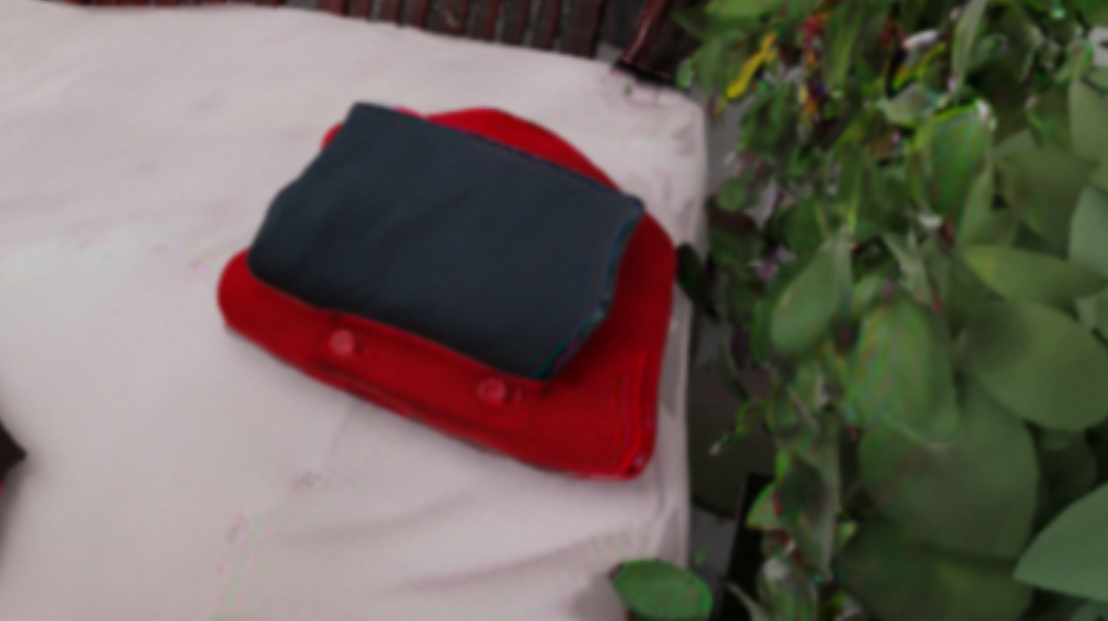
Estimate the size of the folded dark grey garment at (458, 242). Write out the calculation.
Physical span ≈ 29.0 cm
Edge pixels: (287, 183), (612, 296)
Span in pixels = √((612 − 287)² + (296 − 183)²) = 344 px
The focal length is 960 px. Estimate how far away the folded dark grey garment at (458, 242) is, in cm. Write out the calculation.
Depth = focal length × physical span ÷ span in pixels = 960 × 29.0 ÷ 344 = 80.9 cm
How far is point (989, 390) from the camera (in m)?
0.414
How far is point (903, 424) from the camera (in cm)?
45.7
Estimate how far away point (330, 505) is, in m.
0.745
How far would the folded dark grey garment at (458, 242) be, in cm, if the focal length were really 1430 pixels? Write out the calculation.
Depth = focal length × physical span ÷ span in pixels = 1430 × 29.0 ÷ 344 = 120.6 cm
